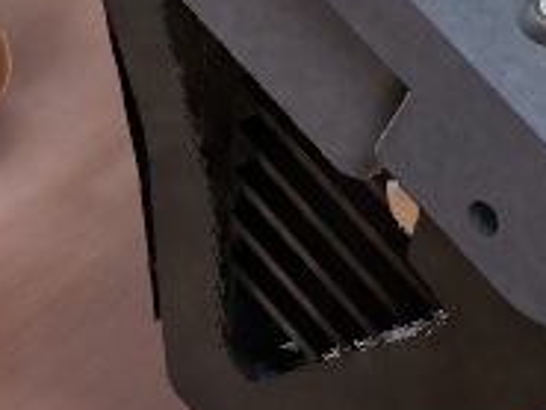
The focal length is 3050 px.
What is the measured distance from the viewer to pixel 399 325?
0.860 ft

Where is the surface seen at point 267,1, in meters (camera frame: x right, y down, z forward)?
(0.000, -0.014, 0.206)

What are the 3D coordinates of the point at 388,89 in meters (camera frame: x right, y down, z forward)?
(0.008, -0.008, 0.201)

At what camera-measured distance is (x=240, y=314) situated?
0.925 ft

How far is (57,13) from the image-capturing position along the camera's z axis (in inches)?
16.74

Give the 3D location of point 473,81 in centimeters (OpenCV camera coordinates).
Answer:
(1.3, -0.8, 19.3)

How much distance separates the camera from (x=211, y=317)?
28.1 cm

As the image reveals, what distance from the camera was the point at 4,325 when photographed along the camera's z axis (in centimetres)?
37.4

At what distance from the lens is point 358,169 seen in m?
0.208

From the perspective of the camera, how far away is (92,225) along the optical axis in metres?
0.389

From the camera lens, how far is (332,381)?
270mm

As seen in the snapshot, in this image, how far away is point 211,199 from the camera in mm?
270
